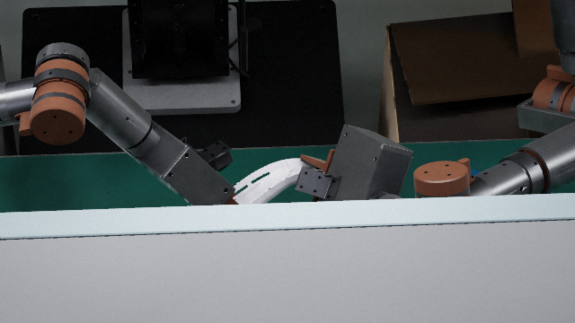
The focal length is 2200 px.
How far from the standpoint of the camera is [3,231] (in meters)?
2.096

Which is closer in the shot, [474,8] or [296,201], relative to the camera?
[296,201]

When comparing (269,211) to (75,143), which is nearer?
(269,211)

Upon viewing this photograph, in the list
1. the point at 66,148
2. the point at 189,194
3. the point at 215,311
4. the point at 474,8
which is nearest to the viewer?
the point at 215,311

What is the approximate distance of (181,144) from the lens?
2338mm

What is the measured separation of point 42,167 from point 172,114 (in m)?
0.520

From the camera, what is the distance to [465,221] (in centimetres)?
211.0

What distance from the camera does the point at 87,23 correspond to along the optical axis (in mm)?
3279

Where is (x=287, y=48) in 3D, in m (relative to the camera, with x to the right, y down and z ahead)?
(0.001, -0.168, 3.258)

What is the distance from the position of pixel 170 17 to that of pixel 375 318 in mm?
1154

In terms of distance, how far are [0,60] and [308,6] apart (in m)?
0.470

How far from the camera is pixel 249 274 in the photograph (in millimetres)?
2074

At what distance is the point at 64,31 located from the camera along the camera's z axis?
3269mm

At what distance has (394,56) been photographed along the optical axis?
10.520 ft

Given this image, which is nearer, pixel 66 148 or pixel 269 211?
pixel 269 211

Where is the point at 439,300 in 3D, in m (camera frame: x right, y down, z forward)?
(0.143, 0.130, 2.060)

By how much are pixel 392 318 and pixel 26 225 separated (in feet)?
1.183

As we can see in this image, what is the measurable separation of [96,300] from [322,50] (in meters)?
1.256

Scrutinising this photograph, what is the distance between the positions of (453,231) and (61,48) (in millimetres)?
468

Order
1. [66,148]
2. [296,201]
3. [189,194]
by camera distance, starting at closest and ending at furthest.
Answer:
[189,194]
[296,201]
[66,148]

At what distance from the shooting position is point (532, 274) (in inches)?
81.82

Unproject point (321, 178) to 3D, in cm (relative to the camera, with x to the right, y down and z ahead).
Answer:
(3.7, 1.9, 243.9)

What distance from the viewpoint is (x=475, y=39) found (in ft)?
10.496
